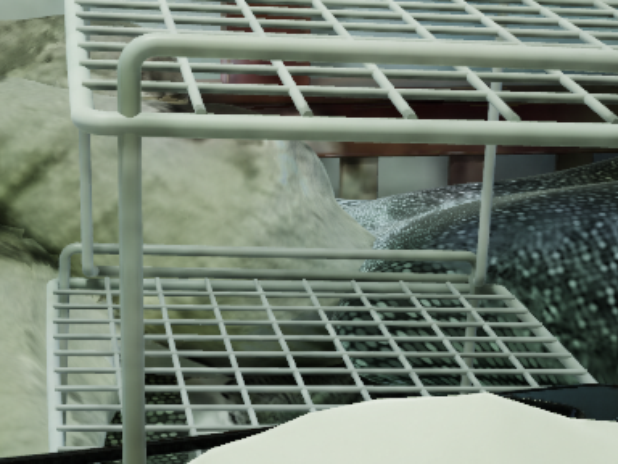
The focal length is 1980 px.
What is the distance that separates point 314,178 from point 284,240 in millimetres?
105

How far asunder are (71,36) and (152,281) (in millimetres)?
481

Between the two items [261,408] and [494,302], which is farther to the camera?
[494,302]

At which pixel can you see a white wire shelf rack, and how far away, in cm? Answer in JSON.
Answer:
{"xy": [269, 285], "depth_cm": 106.4}

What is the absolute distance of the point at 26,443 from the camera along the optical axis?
1.122 metres

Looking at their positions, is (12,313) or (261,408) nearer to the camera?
(261,408)

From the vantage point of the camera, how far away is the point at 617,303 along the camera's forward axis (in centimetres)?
132.2

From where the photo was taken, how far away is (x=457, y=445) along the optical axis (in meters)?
0.219

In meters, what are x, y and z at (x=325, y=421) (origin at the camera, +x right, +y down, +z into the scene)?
(0.002, 0.023, 0.238)

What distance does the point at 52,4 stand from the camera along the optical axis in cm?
184.9

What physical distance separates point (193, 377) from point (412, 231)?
7.54 inches

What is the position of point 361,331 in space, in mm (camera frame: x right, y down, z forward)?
(35, 66, 1324)

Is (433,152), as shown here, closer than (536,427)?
No

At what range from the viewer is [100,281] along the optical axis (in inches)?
41.45

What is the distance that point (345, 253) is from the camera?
1.062m

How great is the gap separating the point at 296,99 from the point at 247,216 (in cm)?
81.9

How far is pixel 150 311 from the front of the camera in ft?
4.333

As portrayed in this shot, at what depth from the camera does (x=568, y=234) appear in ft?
4.419
